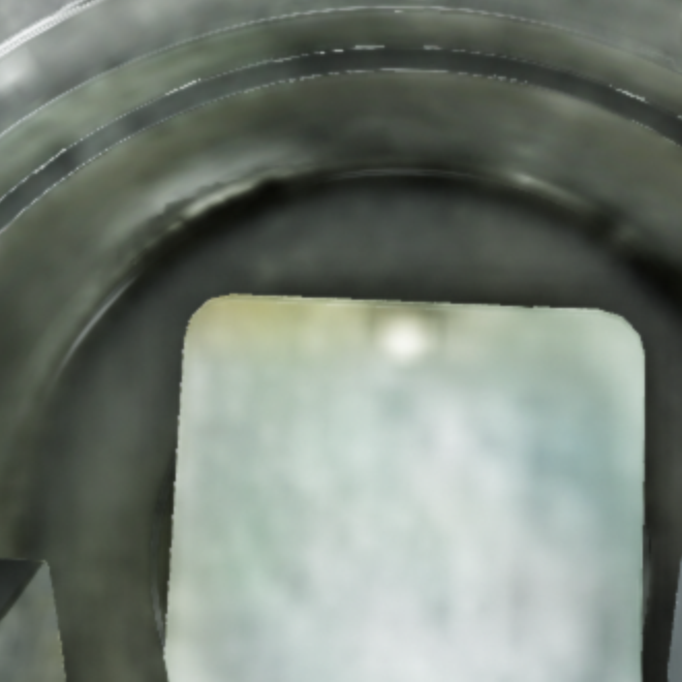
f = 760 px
end effector tip to the spot at [486, 67] distance ... 7.4 cm
